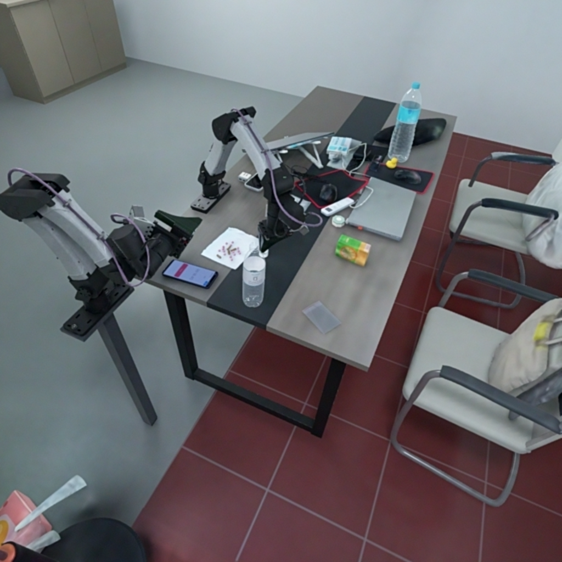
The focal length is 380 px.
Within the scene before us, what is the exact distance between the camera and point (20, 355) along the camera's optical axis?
6.072ft

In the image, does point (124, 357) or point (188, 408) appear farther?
point (188, 408)

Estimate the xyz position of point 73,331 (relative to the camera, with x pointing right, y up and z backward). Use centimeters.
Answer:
(-55.7, -13.5, -103.1)

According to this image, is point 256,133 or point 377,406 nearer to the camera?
point 256,133

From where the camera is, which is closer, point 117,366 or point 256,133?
point 256,133

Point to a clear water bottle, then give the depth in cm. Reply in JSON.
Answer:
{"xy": [408, 100], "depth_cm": 160.3}

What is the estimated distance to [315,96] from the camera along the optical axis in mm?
2261

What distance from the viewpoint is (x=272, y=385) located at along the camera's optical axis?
1818mm

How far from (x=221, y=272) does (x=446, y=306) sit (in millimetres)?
1512

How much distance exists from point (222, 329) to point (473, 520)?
1.357 metres

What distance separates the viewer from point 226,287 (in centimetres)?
119.9

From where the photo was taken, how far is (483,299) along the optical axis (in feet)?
7.326

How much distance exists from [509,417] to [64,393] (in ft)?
5.916

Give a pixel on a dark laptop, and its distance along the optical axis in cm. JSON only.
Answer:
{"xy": [316, 136], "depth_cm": 166.9}

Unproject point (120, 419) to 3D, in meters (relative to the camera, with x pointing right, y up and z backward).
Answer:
(-0.697, -0.599, -1.669)

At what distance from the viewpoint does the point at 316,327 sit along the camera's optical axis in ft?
3.649

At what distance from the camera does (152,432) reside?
1.636 m

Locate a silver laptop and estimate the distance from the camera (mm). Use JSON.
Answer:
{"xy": [386, 215], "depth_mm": 1456}

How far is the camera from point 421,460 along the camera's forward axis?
1.594 m

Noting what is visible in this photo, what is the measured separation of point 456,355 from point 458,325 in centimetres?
15.7
